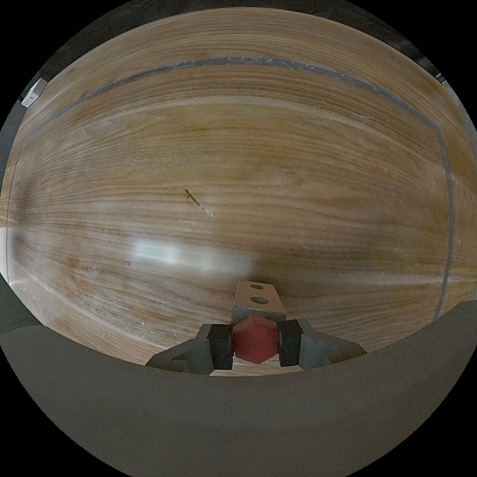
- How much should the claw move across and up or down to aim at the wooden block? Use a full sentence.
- You point straight at the wooden block after moving 0.002 meters right and 0.011 meters up.
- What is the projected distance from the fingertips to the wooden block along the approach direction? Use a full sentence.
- The fingertips would draw even with the wooden block after a forward move of 0.026 meters.
